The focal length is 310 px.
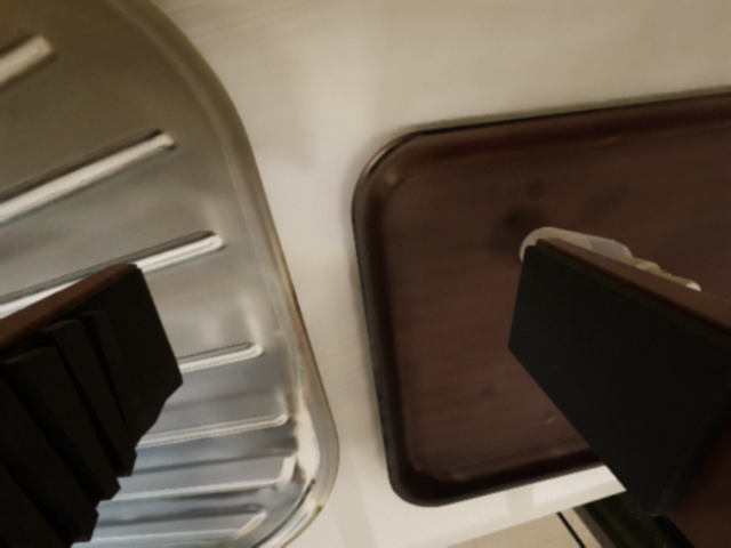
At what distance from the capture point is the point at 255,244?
201 millimetres

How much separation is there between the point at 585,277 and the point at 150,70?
0.222m

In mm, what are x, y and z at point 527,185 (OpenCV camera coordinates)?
(112, -62, 213)

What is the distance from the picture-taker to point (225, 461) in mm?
249

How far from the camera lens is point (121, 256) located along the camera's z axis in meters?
0.192

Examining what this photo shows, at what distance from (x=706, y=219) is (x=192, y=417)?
429mm

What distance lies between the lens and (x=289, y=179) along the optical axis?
0.193 meters

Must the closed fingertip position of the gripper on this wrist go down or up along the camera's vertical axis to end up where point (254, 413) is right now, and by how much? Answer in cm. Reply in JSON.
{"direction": "down", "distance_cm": 10.1}

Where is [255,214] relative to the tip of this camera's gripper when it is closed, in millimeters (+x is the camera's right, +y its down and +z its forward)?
(-66, -46, 129)

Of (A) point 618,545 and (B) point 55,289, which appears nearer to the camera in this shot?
(B) point 55,289

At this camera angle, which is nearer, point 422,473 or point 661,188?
point 661,188

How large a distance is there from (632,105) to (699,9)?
0.085 meters

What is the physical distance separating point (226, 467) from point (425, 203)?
260mm

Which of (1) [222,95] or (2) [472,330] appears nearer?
(1) [222,95]

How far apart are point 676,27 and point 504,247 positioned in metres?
0.175

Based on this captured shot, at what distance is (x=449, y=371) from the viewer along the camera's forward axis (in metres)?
0.250

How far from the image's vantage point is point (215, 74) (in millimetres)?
170

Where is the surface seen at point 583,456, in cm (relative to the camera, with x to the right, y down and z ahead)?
(20.3, 17.0, 28.6)

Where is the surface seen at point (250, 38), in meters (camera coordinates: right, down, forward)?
(-0.063, -0.130, 0.169)

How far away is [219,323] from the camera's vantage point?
0.214 m

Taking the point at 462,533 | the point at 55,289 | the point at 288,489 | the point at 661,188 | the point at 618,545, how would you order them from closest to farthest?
1. the point at 55,289
2. the point at 661,188
3. the point at 288,489
4. the point at 462,533
5. the point at 618,545

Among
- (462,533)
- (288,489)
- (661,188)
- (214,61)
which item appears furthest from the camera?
(462,533)

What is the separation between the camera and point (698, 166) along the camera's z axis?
228 mm

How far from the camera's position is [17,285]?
188 millimetres

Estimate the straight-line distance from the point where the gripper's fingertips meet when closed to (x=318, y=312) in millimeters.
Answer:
163

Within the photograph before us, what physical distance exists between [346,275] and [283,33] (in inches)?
5.76

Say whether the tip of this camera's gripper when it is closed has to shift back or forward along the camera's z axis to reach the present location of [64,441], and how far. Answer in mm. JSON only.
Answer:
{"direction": "back", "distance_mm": 27}
